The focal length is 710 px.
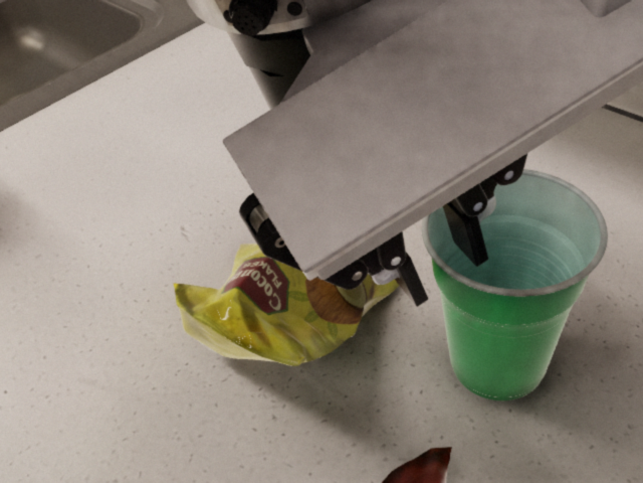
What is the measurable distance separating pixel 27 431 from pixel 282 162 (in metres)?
0.36

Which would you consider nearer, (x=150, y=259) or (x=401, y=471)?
(x=401, y=471)

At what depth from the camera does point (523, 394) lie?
1.384ft

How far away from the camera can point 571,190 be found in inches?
14.83

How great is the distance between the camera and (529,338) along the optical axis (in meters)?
0.37

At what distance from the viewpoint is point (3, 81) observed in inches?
40.16

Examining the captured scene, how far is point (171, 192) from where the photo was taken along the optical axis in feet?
1.97

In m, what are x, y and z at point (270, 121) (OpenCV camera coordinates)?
(-0.012, -0.028, 0.166)

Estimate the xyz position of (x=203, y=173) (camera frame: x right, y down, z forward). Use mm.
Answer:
(-101, -58, 613)

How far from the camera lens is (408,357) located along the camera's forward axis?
454 millimetres

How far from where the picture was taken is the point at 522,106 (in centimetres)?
15.8

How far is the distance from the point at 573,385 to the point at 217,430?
0.22 metres

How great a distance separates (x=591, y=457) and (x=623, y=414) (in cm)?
3.6

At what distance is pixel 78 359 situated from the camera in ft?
1.58

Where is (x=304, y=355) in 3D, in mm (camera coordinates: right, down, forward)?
(-9, 62, 387)

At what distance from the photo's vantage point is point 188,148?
64.1 cm

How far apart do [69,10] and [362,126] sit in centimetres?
92.9

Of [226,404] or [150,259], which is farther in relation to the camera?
[150,259]

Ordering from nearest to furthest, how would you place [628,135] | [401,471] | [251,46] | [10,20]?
[251,46] < [401,471] < [628,135] < [10,20]

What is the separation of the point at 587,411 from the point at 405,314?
0.13 metres

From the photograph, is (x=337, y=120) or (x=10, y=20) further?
(x=10, y=20)

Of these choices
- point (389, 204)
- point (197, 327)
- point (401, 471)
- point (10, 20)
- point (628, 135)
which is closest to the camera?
point (389, 204)

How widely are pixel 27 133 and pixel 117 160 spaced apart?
0.11 meters
